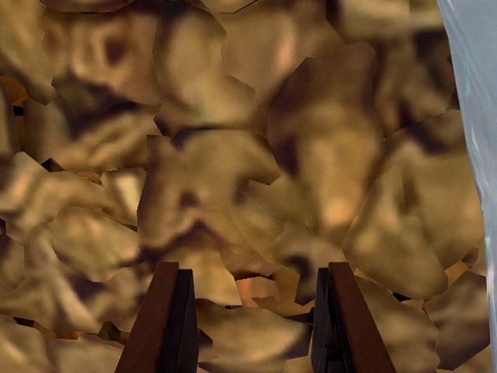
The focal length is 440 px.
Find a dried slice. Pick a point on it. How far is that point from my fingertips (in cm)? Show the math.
Where the fingertips would meet: at (253, 310), depth ≈ 9.8 cm
Dried slice: at (250, 335), depth ≈ 10.4 cm
Ahead = object depth - fingertip depth = 10.4 - 9.8 = 0.6 cm
Right of the fingertips ≈ -0.1 cm
Down from the fingertips ≈ 0.7 cm
Total distance = √(ahead² + right² + down²) = √(0.6² + (-0.1)² + 0.7²) = 0.9 cm
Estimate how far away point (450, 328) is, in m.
0.112
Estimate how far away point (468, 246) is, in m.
0.115
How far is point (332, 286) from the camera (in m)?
0.086
